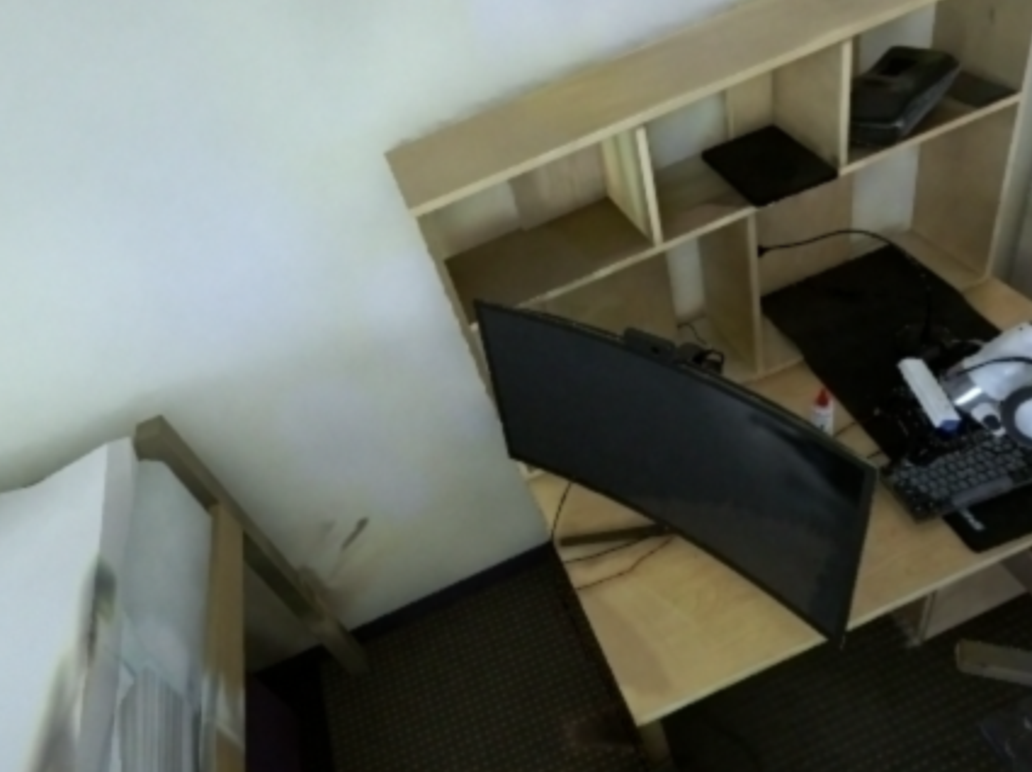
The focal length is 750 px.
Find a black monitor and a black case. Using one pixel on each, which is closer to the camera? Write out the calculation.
Black monitor: at (654, 416), depth ~ 125.3 cm
Black case: at (899, 78), depth ~ 141.3 cm
Compare the depths: 125.3 < 141.3
Closer: black monitor
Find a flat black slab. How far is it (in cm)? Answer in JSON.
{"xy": [778, 163], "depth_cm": 150.7}
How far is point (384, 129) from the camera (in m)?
1.435
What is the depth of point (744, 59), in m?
1.306
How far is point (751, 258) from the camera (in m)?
1.539
